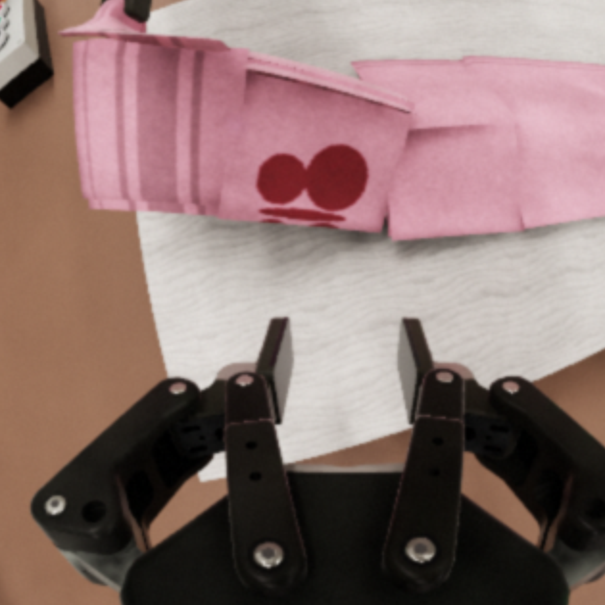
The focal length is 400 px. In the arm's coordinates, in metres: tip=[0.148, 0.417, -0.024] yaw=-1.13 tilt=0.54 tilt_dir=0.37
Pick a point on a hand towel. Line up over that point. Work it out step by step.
Hand towel: at (171, 148)
Going straight down, the gripper lands at: (339, 341)
Error right in the image ≈ -0.078 m
Error up in the image ≈ 0.083 m
Image right, in the arm's axes = (cos(yaw), sin(yaw)) = (cos(-1.13), sin(-1.13)) = (0.427, -0.904)
Image up, in the arm's axes = (-sin(yaw), cos(yaw)) = (0.904, 0.427)
Move = error right × image right + error up × image up = -0.078 × (0.427, -0.904) + 0.083 × (0.904, 0.427) = (0.042, 0.106) m
New position = tip + move = (0.148, 0.417) + (0.042, 0.106) = (0.190, 0.523) m
Distance to move = √(0.042² + 0.106²) = 0.114 m
Lined up to begin with (within 0.02 m)? 0.114 ≥ 0.02, so no
